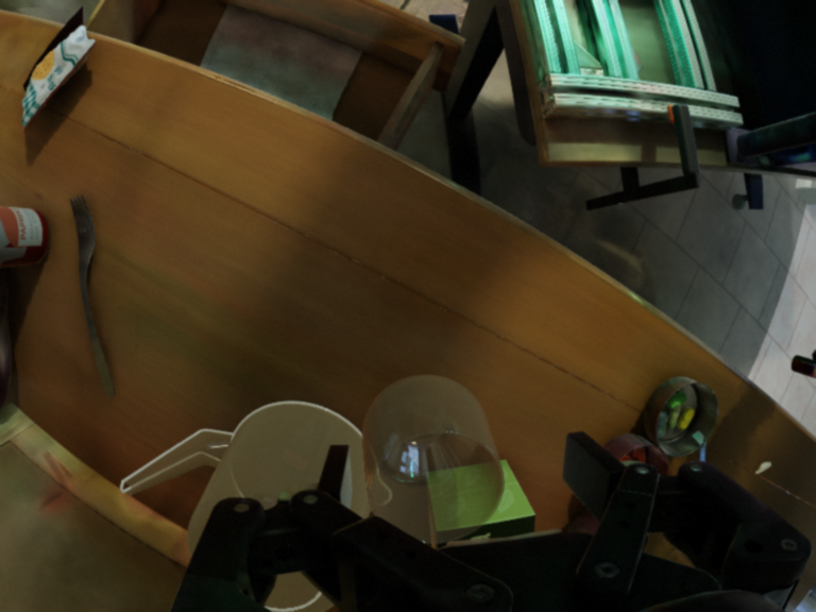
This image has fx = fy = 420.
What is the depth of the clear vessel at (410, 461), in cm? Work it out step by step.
True size ~ 7.2 cm
Endpoints: (364, 468), (497, 449)
Size in pixels = sqrt((497 - 364)**2 + (468 - 449)**2) = 134 px
Depth = focal length * true size / size in pixels = 420 * 7.2 / 134 = 22.6 cm
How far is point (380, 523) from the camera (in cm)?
8.6
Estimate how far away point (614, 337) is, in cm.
31.6
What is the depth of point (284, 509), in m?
0.104
